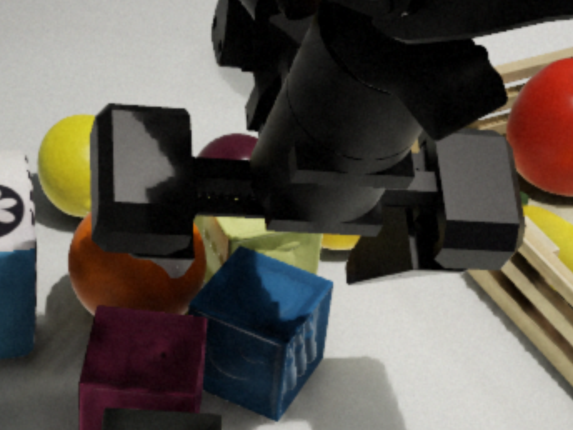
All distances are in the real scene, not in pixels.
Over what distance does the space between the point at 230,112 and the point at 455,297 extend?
0.207 m

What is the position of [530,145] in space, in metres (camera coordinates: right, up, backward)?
(0.143, 0.041, -0.899)

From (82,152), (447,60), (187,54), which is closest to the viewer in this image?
(447,60)

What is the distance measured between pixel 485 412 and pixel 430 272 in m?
0.135

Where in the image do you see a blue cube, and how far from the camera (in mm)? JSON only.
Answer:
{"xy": [262, 294], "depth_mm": 758}

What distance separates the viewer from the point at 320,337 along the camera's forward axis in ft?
2.591

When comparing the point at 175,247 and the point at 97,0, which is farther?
the point at 97,0

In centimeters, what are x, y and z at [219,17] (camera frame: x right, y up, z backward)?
(-2.9, 8.5, -65.5)

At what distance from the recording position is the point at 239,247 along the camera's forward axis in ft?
2.570

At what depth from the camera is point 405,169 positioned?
602 millimetres

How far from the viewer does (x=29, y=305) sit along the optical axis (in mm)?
758

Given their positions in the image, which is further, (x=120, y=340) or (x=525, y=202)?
(x=525, y=202)

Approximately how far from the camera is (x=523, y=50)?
3.468ft

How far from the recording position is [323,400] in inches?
30.73

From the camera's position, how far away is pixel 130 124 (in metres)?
0.633

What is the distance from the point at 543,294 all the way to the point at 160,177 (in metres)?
0.267

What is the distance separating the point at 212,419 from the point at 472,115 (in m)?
0.219

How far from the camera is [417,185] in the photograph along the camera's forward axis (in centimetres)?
66.2
